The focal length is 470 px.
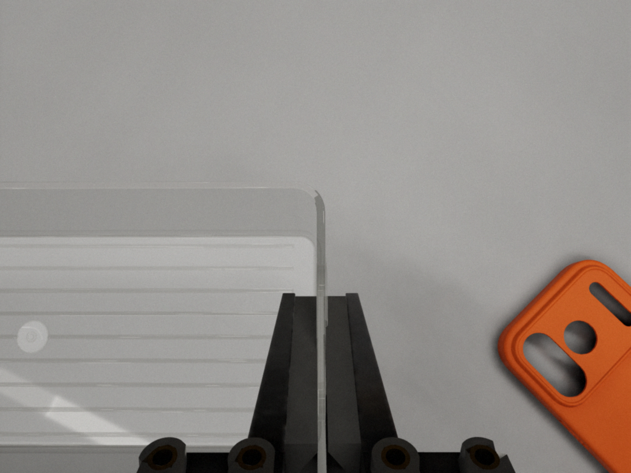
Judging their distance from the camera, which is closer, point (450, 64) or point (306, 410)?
point (306, 410)

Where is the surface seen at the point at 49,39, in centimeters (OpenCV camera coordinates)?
(-16.5, -12.2, 29.2)

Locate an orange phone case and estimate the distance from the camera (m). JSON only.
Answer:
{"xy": [606, 363], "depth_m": 0.235}

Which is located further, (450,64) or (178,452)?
(450,64)

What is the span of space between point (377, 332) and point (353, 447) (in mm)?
148

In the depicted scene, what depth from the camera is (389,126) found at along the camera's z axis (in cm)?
27.7

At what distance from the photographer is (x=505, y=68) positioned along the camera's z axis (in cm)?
28.3

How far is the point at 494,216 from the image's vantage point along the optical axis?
0.870 feet

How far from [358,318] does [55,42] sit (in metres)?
0.27

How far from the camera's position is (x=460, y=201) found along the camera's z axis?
0.27m

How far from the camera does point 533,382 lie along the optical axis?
23.6 cm

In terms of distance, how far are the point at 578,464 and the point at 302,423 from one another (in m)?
0.20

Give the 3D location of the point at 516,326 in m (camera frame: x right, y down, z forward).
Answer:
(0.103, 0.046, 0.242)

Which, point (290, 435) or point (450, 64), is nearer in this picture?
point (290, 435)

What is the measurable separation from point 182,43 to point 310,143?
0.336 feet

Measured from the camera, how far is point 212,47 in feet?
0.95

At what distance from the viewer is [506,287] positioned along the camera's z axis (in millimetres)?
257

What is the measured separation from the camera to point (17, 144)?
0.28 meters
